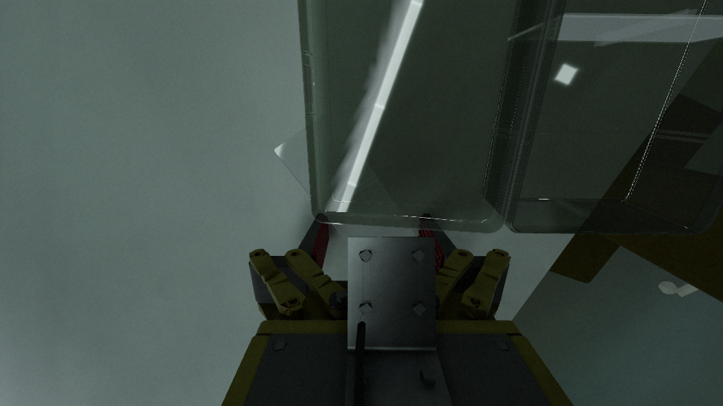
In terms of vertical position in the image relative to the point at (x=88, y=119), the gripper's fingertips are further down.
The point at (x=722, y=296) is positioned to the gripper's right.
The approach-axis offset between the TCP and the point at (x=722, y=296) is 6.0 cm.
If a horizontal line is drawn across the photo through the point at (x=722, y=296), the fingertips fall above it.
